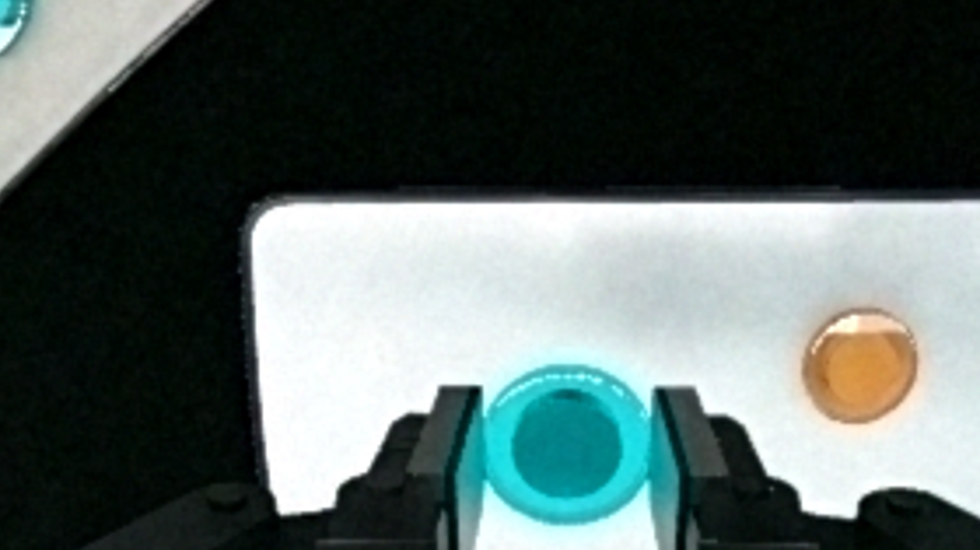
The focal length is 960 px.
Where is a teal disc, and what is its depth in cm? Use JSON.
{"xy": [565, 418], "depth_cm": 15.1}
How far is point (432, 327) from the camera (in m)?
0.225
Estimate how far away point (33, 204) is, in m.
0.226
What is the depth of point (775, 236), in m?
0.221
